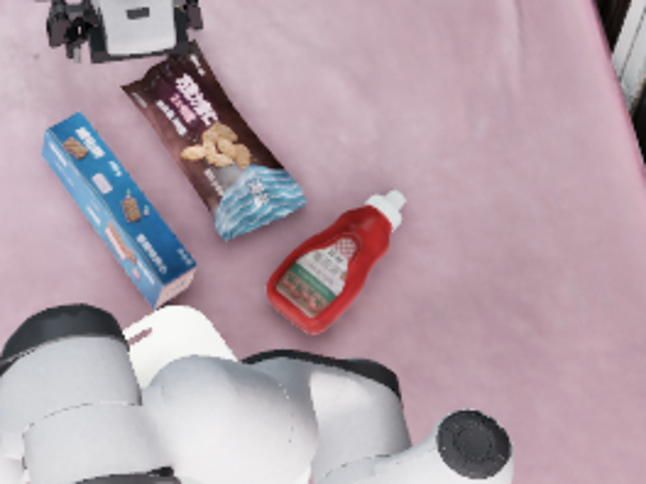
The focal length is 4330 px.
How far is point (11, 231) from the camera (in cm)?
440.7
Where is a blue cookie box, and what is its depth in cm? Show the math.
Location: (172, 272)
Edges: (56, 123), (179, 292)
Apparent size = √((179 − 56)² + (292 − 123)²) = 209 px
True size ≈ 21.6 cm
Depth = focal length × true size / apparent size = 4330 × 21.6 / 209 = 447.5 cm
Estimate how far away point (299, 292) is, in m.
4.352
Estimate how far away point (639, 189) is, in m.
4.463
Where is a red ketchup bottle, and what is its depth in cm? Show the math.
Location: (358, 240)
Edges: (284, 316), (385, 215)
Apparent size = √((385 − 284)² + (316 − 215)²) = 143 px
True size ≈ 14.8 cm
Depth = focal length × true size / apparent size = 4330 × 14.8 / 143 = 448.1 cm
